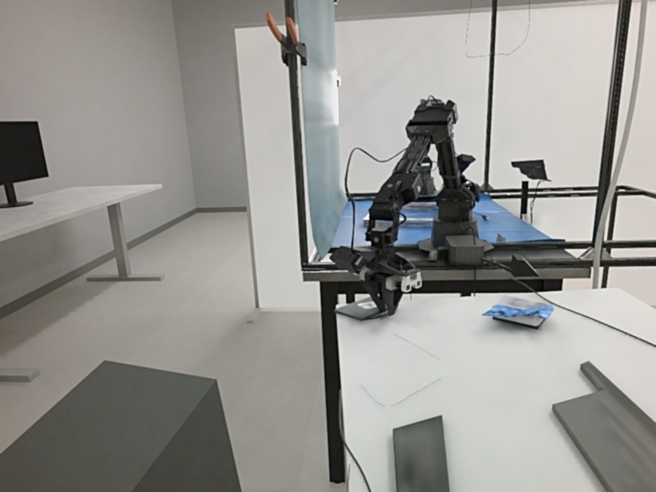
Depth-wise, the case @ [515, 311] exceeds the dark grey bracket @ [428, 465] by 0.35 metres.
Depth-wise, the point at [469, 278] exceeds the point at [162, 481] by 0.82 metres.
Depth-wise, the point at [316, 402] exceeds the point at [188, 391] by 1.47 metres.
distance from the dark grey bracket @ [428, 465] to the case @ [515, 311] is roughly 0.44 metres
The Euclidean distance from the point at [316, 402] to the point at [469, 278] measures 0.99 metres.
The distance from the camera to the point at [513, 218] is 1.75 metres.
